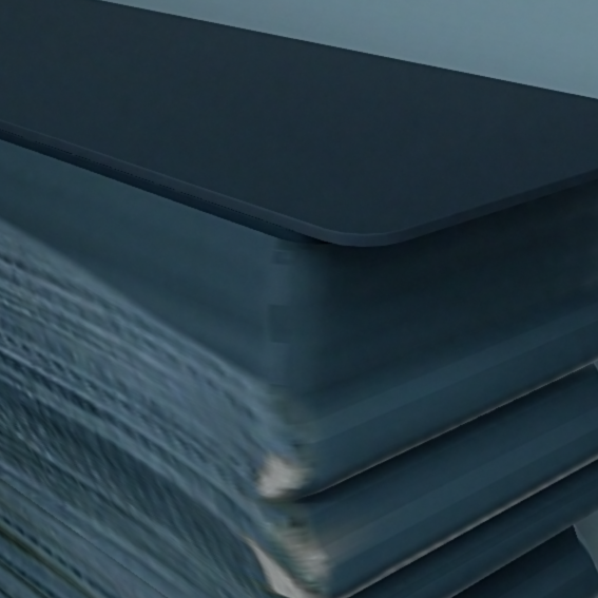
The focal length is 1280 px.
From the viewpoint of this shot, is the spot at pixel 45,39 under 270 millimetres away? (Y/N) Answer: N.
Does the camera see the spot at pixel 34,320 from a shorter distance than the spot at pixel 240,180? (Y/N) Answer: N.
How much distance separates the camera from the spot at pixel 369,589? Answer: 234 millimetres.
